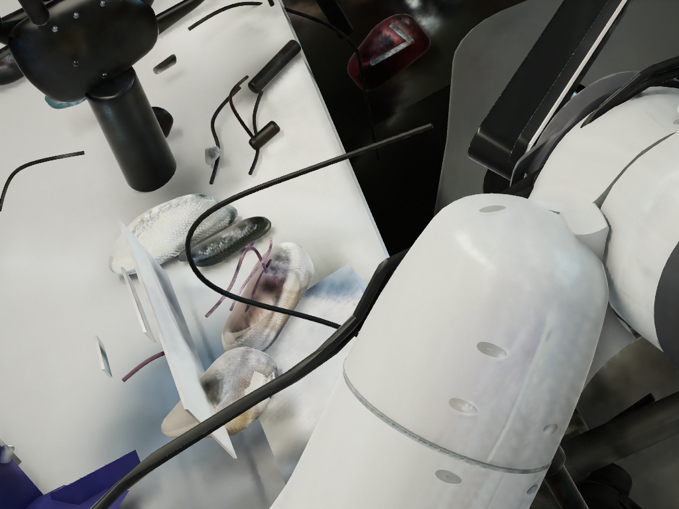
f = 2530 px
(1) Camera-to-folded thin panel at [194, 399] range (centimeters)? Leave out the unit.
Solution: 180
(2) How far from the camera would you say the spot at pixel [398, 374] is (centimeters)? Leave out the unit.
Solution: 117
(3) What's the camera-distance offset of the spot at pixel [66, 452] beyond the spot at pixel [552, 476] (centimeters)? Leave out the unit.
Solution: 31
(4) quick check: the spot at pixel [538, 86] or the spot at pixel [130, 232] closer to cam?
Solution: spot at pixel [538, 86]
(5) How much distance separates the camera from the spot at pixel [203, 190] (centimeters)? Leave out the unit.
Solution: 211
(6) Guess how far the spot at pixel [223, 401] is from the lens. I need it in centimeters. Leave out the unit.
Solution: 184
